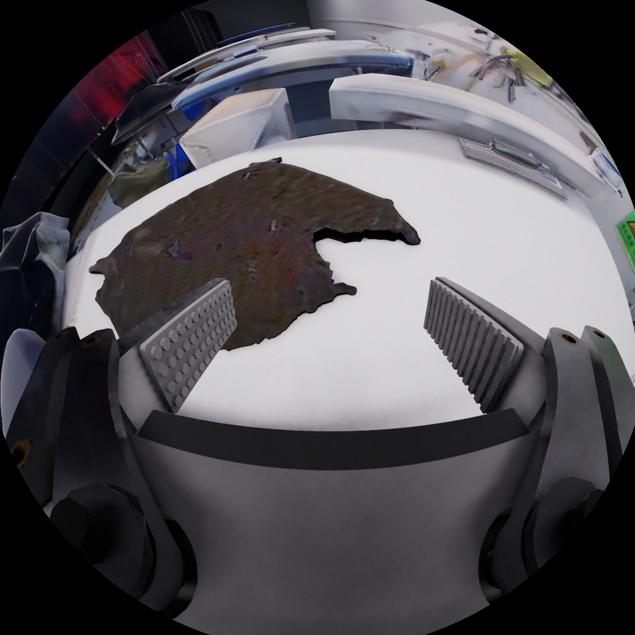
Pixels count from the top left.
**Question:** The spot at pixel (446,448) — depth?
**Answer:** around 2.0 cm

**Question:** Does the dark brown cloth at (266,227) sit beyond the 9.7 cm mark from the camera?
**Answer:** yes

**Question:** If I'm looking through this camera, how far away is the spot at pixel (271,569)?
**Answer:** around 1.0 cm

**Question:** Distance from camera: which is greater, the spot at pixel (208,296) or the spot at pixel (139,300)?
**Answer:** the spot at pixel (139,300)

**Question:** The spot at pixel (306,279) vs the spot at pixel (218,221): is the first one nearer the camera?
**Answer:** yes

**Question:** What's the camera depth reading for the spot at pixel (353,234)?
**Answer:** around 23.6 cm

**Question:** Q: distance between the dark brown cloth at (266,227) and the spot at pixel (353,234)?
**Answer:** around 9.3 cm

